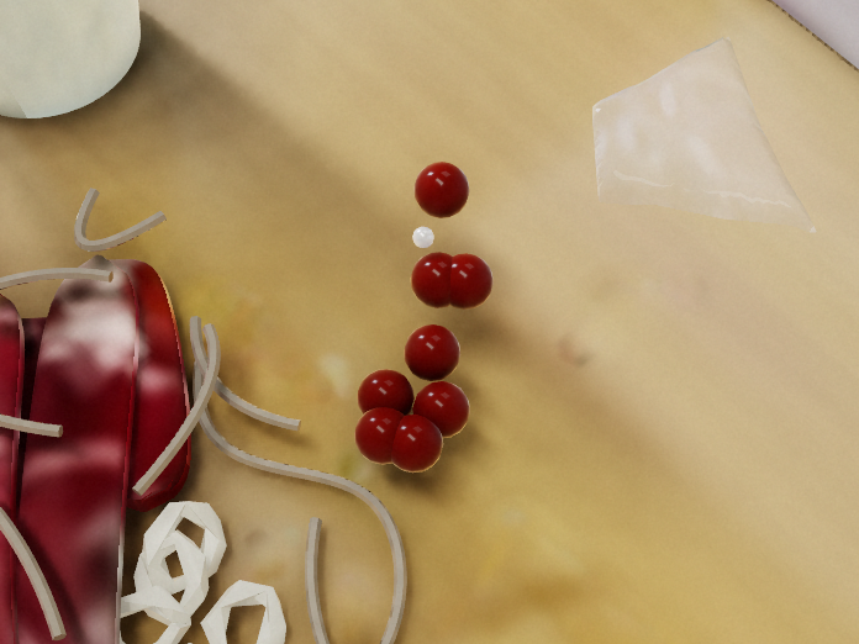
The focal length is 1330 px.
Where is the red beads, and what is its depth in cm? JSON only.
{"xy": [428, 358], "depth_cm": 24.9}
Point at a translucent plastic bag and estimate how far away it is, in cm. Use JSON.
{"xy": [663, 154], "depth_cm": 29.0}
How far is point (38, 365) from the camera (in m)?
0.262
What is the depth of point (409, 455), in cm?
24.4
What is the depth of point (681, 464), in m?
0.266
